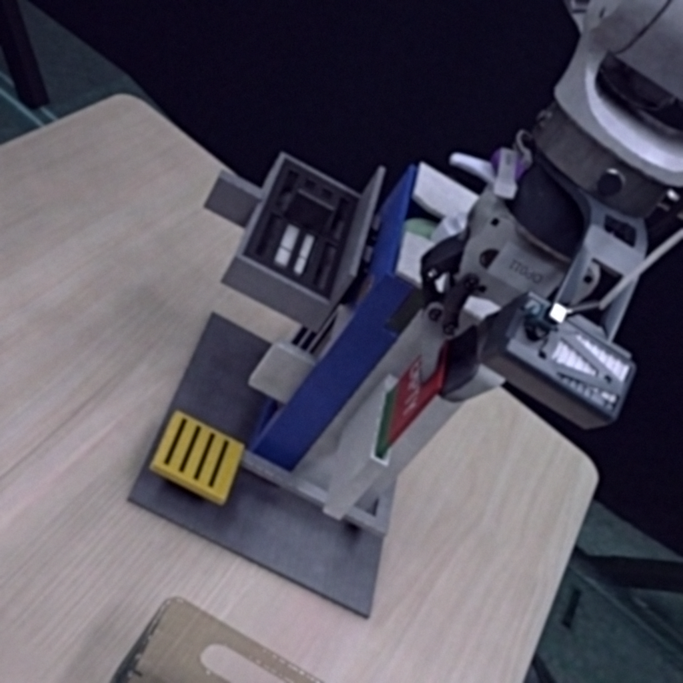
Could you figure out which of the dark grey slotted tray near (306, 203) and the brown translucent basket near (176, 625) is farther away?
the dark grey slotted tray
Need to know how much deeper the spot at (359, 555) is than the sign near (409, 391). No need to be exact.
13 cm
Which is the more distant of the spot at (111, 319) and the drip tray near (303, 307)?
the spot at (111, 319)
